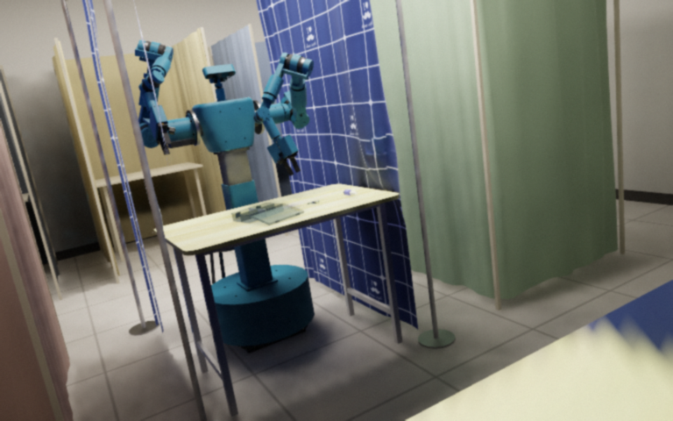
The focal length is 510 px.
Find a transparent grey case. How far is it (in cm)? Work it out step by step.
Pixel: (274, 210)
Edge pixels: (231, 214), (299, 214)
Size in the image = 299 - 231 = 68 px
Real size ~ 31.2 cm
Distance = focal length * real size / size in the image = 510 * 31.2 / 68 = 234.0 cm
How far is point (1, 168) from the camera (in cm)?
215.4
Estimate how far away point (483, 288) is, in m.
2.80
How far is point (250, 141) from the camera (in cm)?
258.3
